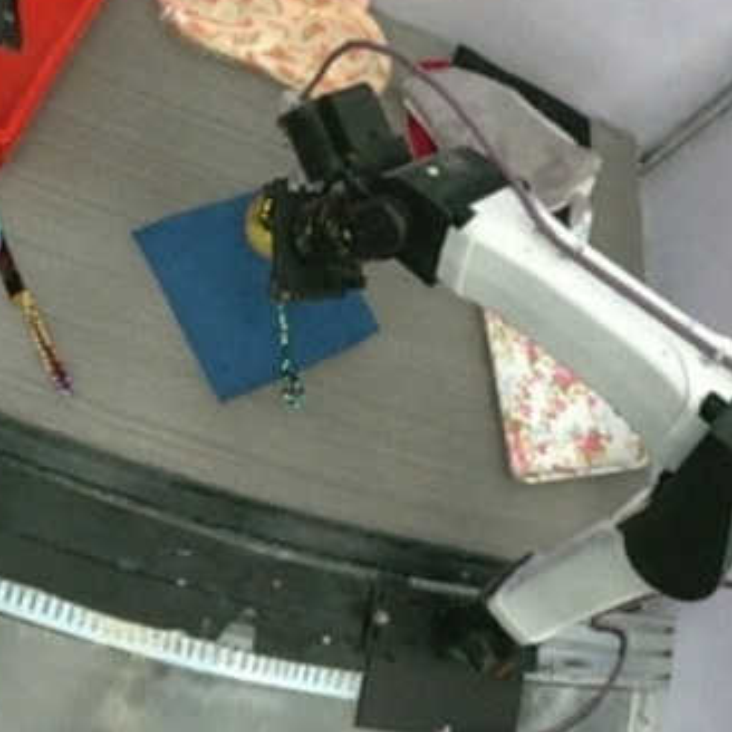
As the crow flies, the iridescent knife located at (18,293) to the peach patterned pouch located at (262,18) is 45.5 cm.
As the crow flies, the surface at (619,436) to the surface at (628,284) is 54.6 cm.
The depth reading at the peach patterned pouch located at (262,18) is 82.2 cm.
